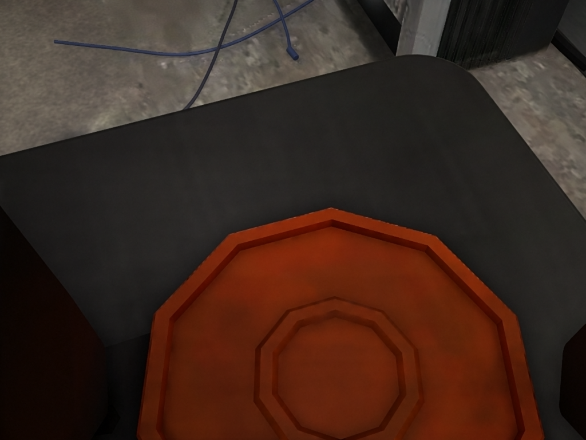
If I drew a straight line from point (577,370) to point (571,315), how long would it be?
A: 1 cm
B: 8 cm
C: 4 cm
D: 2 cm
Answer:
C
Point (501,136) is how far from point (278,120)?
A: 6 cm
B: 8 cm
C: 4 cm
Answer:
A
Compute the depth of point (571,315) in camera coordinates.
A: 13 cm
B: 2 cm
C: 7 cm
D: 4 cm
Answer:
A
Checking: how far is point (124,335) from my camera right now?
A: 12 cm
B: 24 cm
Answer:
A
How far apart, point to point, are point (339,217) and point (124,335)?
A: 5 cm
B: 3 cm
Answer:
A
What's the camera depth reading for point (339,217)?
A: 16 cm
B: 11 cm
C: 5 cm
D: 8 cm
Answer:
B
What is the distance between the camera and point (278,120)?
A: 24 cm
B: 16 cm
Answer:
B
Does point (501,136) appear deeper in the image than point (577,370)?
A: No
B: Yes
Answer:
B
